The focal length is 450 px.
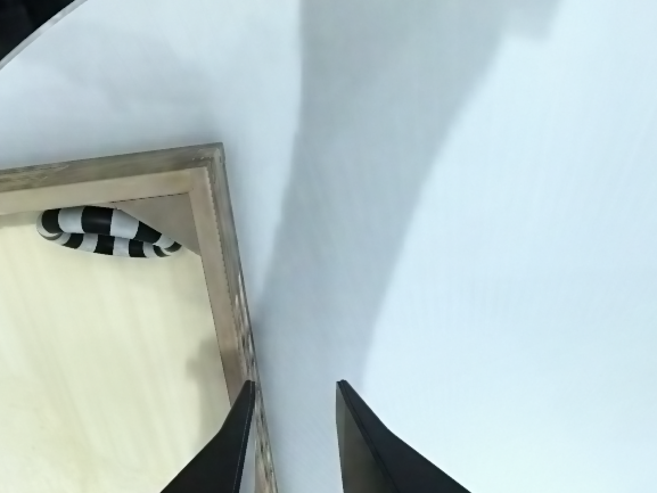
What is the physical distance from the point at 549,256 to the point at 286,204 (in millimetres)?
139

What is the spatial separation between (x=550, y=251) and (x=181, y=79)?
0.660 ft

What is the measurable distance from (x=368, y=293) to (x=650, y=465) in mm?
229

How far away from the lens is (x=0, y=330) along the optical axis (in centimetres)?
22.4

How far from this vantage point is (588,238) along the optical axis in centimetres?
25.0

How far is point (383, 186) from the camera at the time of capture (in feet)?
0.737

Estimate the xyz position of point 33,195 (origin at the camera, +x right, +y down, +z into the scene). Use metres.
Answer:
(-0.109, -0.019, 0.151)

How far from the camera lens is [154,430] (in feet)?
0.862

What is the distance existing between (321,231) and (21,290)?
0.163 m

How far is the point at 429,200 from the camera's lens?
0.757 ft

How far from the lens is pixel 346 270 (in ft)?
0.787

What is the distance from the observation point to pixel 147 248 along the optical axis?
0.668ft

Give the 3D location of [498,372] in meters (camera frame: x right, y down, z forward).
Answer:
(0.095, 0.074, 0.278)

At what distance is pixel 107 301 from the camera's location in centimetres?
22.6

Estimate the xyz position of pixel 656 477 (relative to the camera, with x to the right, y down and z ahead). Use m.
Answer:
(0.208, 0.151, 0.326)

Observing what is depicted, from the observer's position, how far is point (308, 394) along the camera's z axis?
0.882 feet

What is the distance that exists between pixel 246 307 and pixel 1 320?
13.7 cm

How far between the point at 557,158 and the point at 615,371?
0.456 feet
